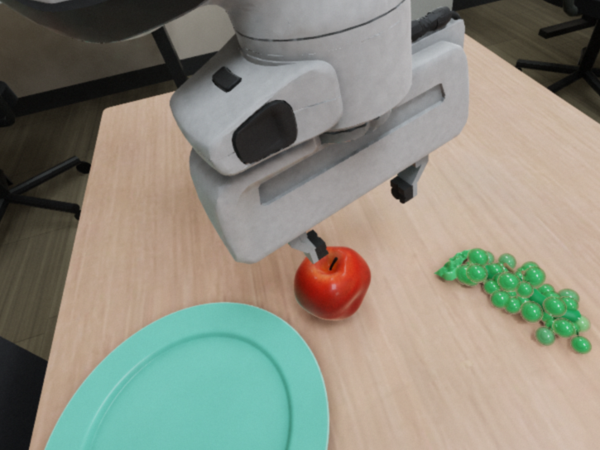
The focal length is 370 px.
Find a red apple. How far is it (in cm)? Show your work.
Location: (316, 286)
Edge pixels: (314, 315), (348, 247)
Span in pixels = √((348 - 314)² + (315 - 247)²) = 76 px
True span ≈ 7.1 cm
Depth = focal length × true span / span in pixels = 370 × 7.1 / 76 = 34.6 cm
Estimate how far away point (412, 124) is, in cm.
24.4
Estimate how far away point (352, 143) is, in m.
0.23
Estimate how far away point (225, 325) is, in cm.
37.2
